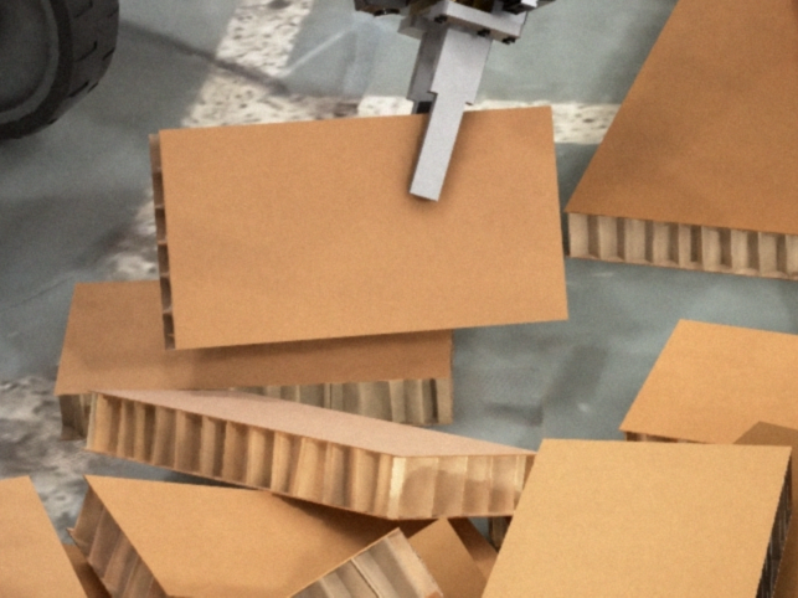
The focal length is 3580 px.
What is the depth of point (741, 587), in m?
1.25
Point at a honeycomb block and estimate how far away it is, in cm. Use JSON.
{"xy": [386, 477], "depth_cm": 144.7}
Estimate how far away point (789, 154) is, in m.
1.78
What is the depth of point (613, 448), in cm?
136.2
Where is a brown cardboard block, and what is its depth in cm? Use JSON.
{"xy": [250, 272], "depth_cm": 158.1}
